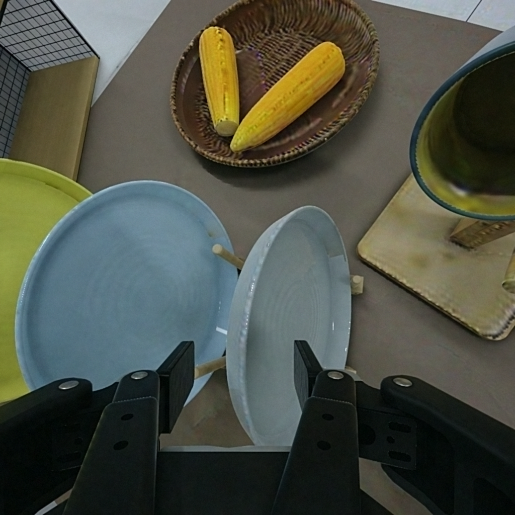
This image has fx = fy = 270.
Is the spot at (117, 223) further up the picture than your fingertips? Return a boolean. true
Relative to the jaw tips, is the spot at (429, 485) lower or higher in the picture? lower
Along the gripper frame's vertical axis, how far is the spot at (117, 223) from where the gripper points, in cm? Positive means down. -7.4
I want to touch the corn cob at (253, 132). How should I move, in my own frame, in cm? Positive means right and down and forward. (0.1, -20.5, 20.5)
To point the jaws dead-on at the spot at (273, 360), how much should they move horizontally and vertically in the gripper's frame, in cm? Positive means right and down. (1.8, 2.3)
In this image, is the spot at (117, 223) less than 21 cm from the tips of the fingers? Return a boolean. true
